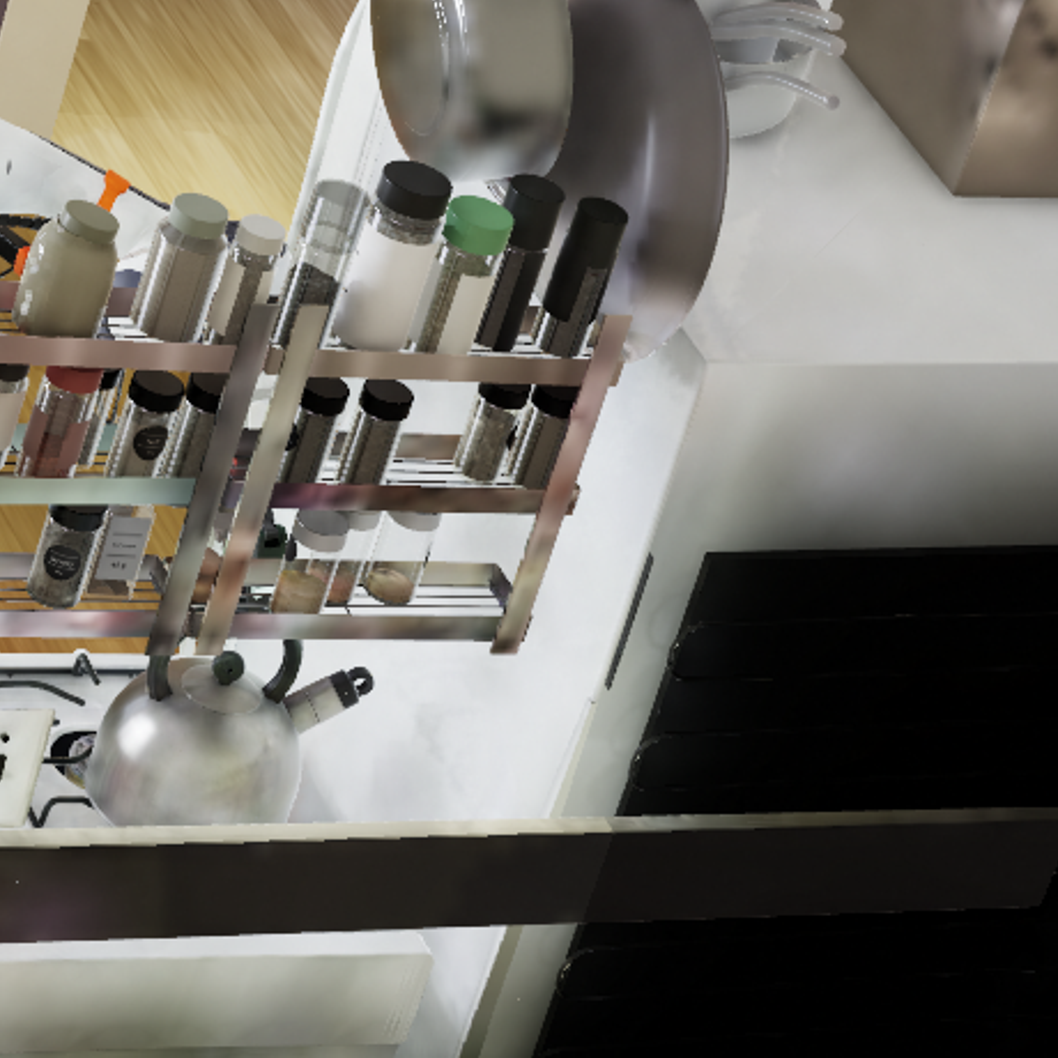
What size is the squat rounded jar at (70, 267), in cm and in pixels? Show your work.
Actual size ≈ 10.4 cm
Opposite edges: (51, 335), (89, 202)
Apparent size = sqrt((89 - 51)^2 + (335 - 202)^2) = 138 px
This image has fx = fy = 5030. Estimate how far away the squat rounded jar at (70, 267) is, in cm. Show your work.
Distance = focal length * actual size / apparent size = 5030 * 10.4 / 138 = 379.1 cm
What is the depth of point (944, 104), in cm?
449.4
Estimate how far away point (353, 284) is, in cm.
390.9
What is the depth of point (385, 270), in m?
3.89
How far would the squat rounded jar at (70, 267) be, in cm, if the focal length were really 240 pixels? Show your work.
Distance = focal length * actual size / apparent size = 240 * 10.4 / 138 = 18.1 cm
